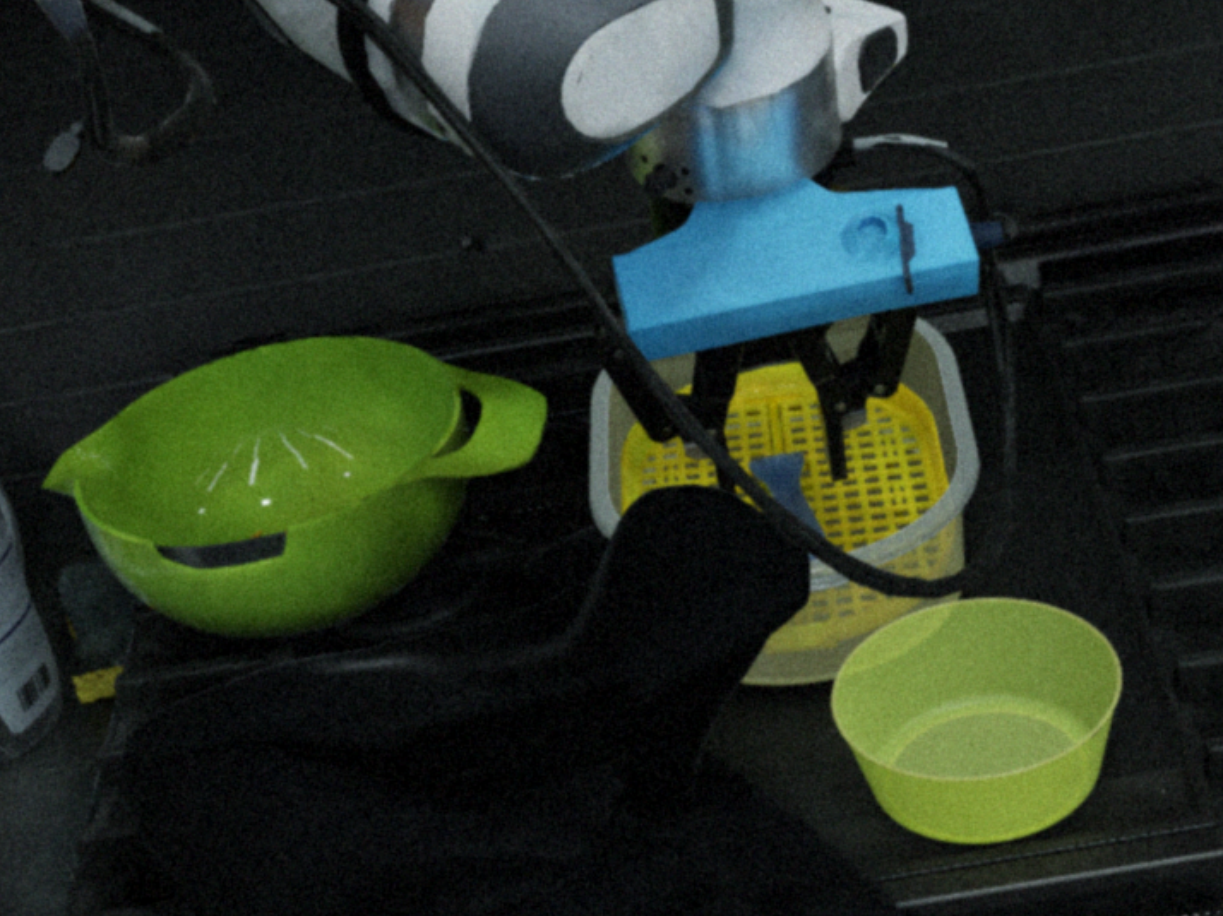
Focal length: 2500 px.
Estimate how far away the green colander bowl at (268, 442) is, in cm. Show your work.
Physical size ≈ 19.0 cm
Opposite edges: (132, 593), (447, 364)
Size in pixels = √((447 - 132)² + (593 - 364)²) = 389 px
Depth = focal length × physical size / size in pixels = 2500 × 19.0 / 389 = 122.1 cm
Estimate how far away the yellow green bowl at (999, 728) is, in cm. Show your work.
Physical size ≈ 11.6 cm
Opposite edges: (834, 720), (1111, 720)
Size in pixels = 1111 - 834 = 277 px
Depth = focal length × physical size / size in pixels = 2500 × 11.6 / 277 = 104.7 cm
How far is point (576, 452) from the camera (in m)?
1.334
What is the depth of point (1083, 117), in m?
1.416
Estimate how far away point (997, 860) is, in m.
0.988
